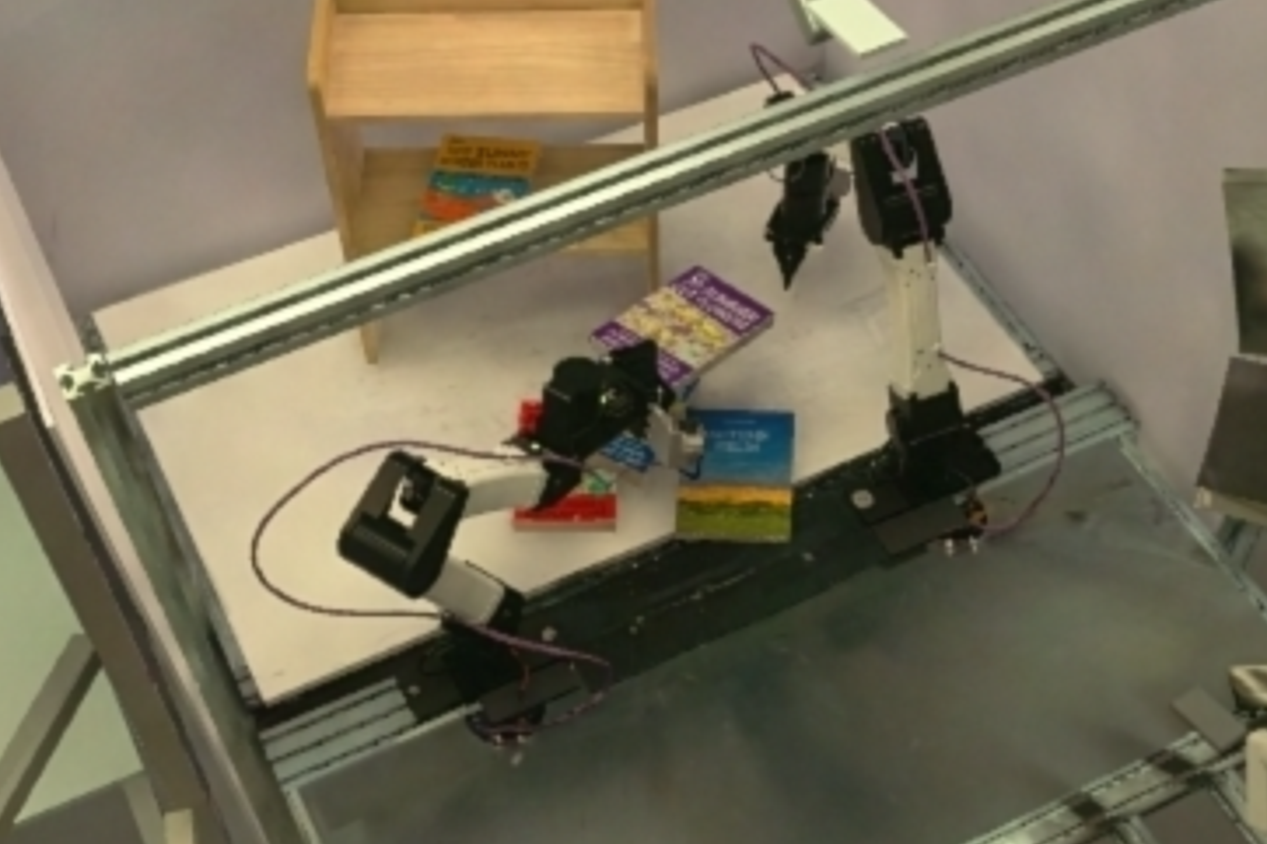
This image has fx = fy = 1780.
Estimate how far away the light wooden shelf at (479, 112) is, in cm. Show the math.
Actual size ≈ 39.7 cm
Edges: (315, 116), (657, 109)
Size in pixels = √((657 − 315)² + (116 − 109)²) = 342 px
Distance = focal length × actual size ÷ size in pixels = 1780 × 39.7 ÷ 342 = 206.6 cm
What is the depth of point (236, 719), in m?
1.478
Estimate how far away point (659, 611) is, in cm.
218.0
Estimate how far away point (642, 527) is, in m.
2.256
